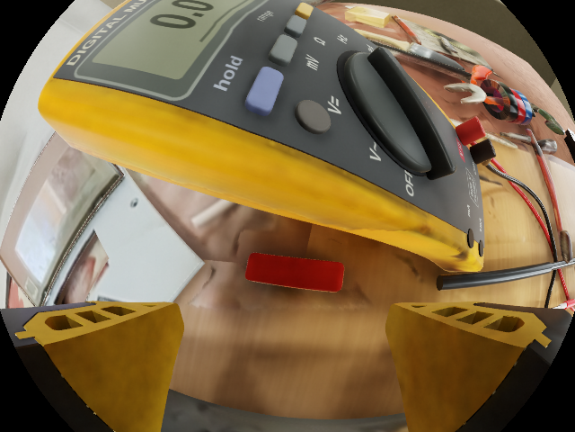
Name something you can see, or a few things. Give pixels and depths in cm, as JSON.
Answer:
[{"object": "yellow multimeter", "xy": [358, 142], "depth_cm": 4.4}, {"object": "small red block", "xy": [295, 269], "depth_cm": 10.7}]

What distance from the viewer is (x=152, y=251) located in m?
0.13

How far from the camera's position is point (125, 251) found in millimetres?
132

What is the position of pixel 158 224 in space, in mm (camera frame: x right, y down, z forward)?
(-97, 6, 137)

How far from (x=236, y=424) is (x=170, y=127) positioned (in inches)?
5.48

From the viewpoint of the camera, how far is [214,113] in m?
0.03

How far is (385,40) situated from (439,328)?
0.31m

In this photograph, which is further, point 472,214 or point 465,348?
point 472,214

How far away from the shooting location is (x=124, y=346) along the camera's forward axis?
0.04m

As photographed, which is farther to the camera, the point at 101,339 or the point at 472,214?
the point at 472,214

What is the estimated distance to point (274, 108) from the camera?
0.04 metres

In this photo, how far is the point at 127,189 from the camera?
0.16 meters

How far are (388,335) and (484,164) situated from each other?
0.12 m

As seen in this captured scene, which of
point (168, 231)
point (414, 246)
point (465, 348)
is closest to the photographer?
point (465, 348)

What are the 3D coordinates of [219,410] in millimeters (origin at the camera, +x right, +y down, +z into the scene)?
(-42, 121, 85)

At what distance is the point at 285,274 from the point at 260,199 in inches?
2.75

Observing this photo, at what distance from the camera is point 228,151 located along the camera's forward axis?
0.03m

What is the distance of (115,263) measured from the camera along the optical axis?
0.425ft
